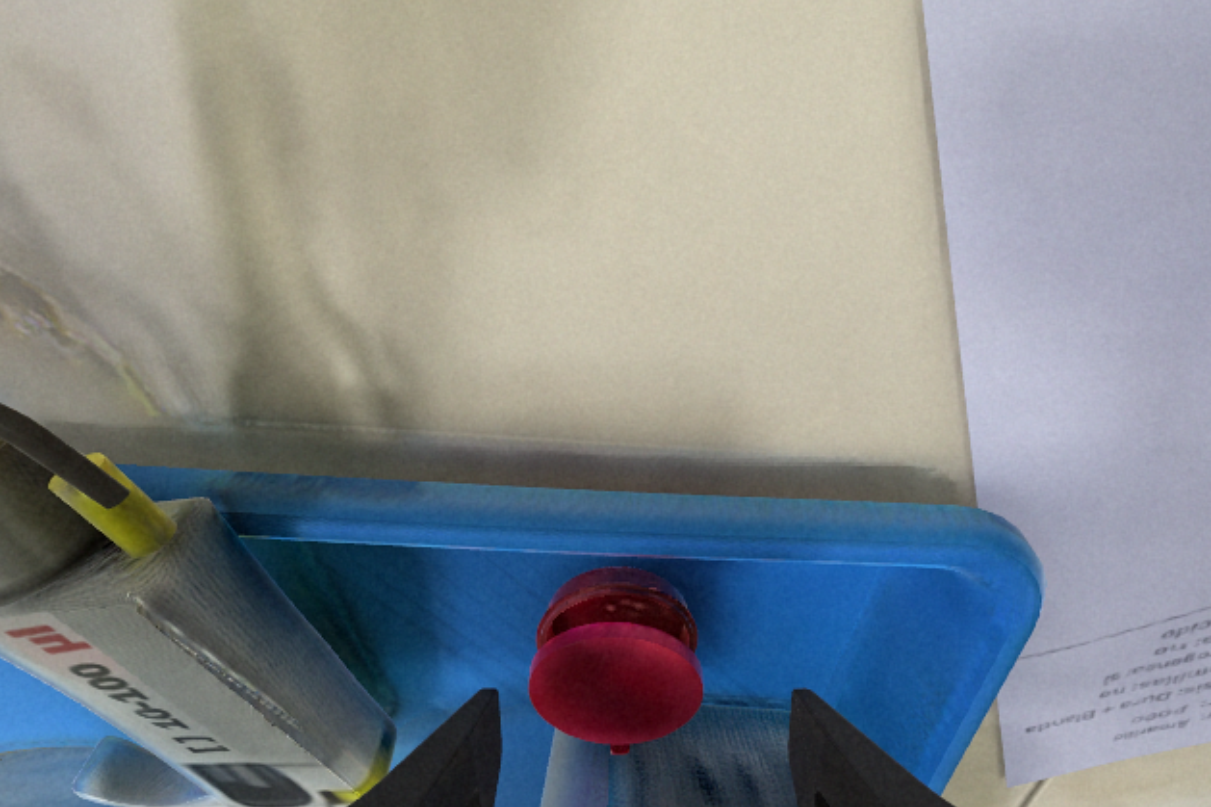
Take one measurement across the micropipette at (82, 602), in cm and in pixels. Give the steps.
Real span ≈ 3.8 cm
Endpoints: (11, 662), (205, 499)
Apparent span = sqrt((205 - 11)^2 + (662 - 499)^2) = 253 px
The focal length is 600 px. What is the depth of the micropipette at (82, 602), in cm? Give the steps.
Depth = focal length * real span / apparent span = 600 * 3.8 / 253 = 9.0 cm
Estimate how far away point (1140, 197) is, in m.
0.097
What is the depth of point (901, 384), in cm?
11.5
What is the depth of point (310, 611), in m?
0.140
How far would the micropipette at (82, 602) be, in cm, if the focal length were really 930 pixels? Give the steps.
Depth = focal length * real span / apparent span = 930 * 3.8 / 253 = 14.0 cm
